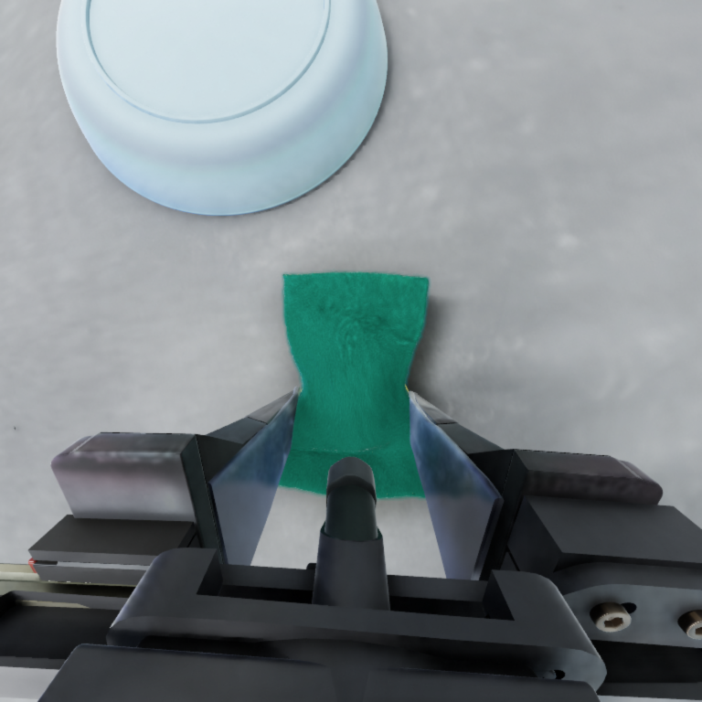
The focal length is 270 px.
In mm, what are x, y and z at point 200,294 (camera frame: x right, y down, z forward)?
(-87, -33, 155)

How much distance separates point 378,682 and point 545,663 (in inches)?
0.74

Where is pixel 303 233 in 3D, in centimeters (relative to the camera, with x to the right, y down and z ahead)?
(-2.8, -6.9, 15.7)

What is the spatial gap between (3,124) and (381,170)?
0.237 m

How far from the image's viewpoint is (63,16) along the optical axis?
143mm

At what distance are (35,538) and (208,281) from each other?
16.8 cm

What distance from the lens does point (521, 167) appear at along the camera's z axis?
0.158 meters

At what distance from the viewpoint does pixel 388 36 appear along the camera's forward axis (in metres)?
0.166

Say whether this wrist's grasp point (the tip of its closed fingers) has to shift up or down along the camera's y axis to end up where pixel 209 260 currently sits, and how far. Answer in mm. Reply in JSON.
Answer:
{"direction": "up", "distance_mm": 78}

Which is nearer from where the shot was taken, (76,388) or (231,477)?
(231,477)

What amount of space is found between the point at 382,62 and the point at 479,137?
0.071 meters

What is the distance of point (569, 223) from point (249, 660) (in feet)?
0.702

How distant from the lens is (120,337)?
0.154 metres

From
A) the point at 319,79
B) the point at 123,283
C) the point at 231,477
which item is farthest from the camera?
the point at 123,283

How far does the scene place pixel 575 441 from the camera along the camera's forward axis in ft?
0.473

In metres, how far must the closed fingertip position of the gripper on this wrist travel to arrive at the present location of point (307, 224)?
0.106

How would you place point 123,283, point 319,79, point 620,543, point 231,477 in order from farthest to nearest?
point 123,283
point 319,79
point 231,477
point 620,543

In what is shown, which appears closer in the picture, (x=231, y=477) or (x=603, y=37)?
(x=231, y=477)

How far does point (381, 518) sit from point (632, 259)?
201mm

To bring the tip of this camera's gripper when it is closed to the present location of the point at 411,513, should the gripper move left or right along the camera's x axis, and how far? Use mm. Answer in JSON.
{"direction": "right", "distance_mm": 31}

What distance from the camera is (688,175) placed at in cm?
15.5

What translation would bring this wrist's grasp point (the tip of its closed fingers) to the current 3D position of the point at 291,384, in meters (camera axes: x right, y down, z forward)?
(-0.035, -0.006, 0.017)

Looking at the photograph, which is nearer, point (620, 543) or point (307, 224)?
point (620, 543)

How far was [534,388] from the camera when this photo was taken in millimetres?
147

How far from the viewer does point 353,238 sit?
0.156m

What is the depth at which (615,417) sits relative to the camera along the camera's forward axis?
5.70 inches

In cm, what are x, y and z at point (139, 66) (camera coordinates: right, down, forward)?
(-10.9, -14.7, 13.9)
